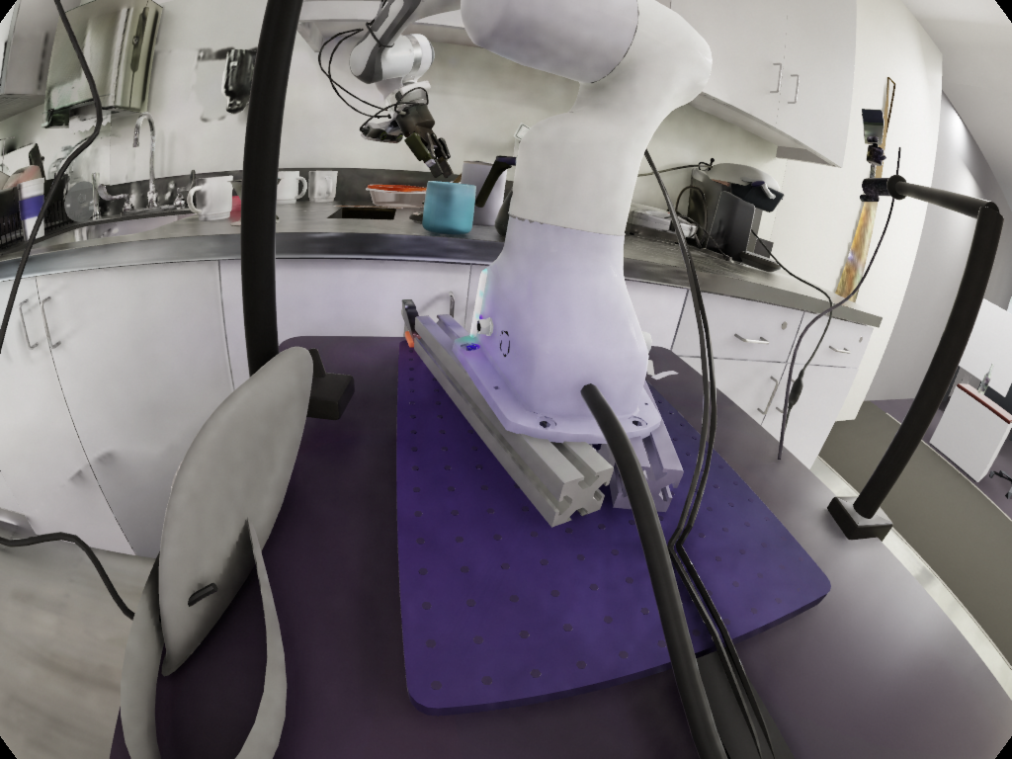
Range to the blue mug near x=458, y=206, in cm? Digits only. 63.7
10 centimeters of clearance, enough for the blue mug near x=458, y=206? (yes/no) Yes.
